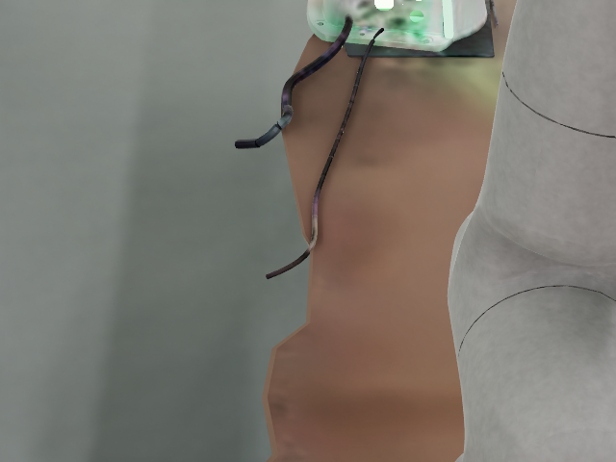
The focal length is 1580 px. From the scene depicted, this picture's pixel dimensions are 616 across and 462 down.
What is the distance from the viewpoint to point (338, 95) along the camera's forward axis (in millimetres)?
1831

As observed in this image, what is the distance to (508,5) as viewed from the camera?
200.7 centimetres

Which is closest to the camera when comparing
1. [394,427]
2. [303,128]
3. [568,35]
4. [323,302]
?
[568,35]

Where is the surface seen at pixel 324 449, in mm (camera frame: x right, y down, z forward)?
(15, 190, 1374)

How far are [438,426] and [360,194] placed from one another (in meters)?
0.354

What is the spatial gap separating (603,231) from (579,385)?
88mm

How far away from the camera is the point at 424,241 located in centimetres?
161.3

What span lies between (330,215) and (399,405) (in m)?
0.291

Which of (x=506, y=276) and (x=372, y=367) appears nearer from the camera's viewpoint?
(x=506, y=276)

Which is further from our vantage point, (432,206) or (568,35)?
(432,206)

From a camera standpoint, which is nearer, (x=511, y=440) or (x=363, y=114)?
(x=511, y=440)

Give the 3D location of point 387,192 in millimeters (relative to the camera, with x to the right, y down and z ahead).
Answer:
(84, -41, 1681)

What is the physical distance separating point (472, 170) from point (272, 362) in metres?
0.376

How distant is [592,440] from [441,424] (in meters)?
0.574

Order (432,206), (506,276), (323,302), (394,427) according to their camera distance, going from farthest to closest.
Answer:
(432,206) → (323,302) → (394,427) → (506,276)

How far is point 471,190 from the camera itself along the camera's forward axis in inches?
66.36

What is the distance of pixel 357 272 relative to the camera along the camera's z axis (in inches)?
61.84

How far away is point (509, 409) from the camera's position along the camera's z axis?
2.817ft

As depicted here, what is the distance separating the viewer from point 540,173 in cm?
81.3

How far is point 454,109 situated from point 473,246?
2.956 ft

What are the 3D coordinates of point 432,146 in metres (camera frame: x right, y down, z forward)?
(0.138, -0.093, 1.750)

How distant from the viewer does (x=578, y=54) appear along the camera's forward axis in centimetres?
76.8

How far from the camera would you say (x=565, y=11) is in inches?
30.10
